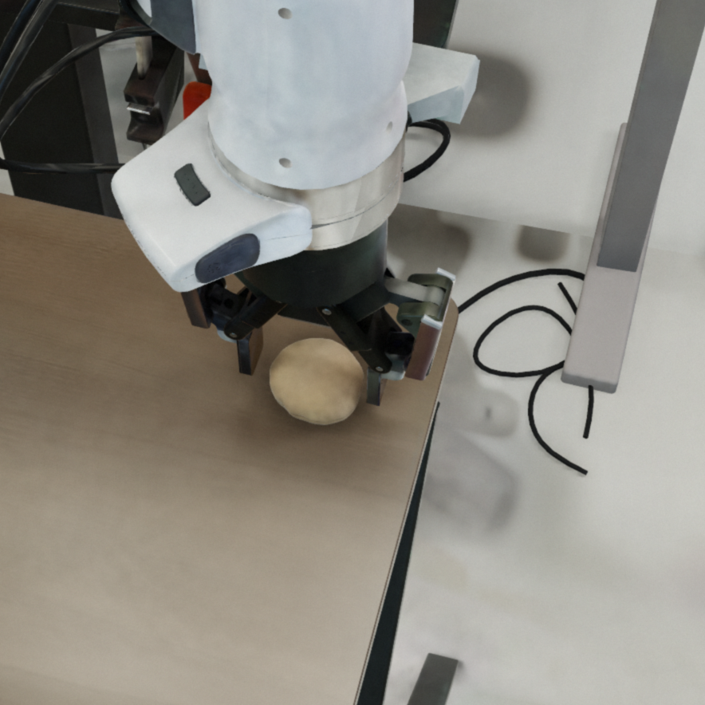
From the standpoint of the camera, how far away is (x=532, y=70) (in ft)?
6.528

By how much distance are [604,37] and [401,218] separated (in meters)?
0.378

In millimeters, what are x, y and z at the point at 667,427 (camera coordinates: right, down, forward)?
(332, 78, 1723)

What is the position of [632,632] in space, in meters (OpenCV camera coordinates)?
(0.273, 0.274, 1.598)

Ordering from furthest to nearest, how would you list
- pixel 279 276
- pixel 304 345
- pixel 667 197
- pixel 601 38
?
pixel 601 38 > pixel 667 197 > pixel 304 345 > pixel 279 276

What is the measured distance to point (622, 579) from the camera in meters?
1.629

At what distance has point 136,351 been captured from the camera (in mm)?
934

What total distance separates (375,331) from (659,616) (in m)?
0.861

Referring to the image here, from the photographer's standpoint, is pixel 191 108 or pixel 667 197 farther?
pixel 667 197

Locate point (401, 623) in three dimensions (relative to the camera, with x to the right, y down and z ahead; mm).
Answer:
(48, 265, 1602)

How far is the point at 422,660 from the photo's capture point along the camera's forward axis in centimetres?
158.1

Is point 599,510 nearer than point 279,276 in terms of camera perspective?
No

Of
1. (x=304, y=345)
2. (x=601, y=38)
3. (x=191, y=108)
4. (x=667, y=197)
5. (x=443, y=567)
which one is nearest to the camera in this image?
(x=304, y=345)

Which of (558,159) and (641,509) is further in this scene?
(558,159)

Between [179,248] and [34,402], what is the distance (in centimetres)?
24.5

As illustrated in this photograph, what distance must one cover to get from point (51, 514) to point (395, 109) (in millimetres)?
319

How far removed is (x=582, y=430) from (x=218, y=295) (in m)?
0.916

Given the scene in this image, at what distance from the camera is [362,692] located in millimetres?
1049

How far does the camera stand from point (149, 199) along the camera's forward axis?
71.8 centimetres

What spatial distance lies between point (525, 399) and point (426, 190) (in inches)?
11.76

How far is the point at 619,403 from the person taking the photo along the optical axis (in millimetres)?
1738

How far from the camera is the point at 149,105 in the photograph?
1002 mm

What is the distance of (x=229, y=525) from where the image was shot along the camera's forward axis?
876 mm
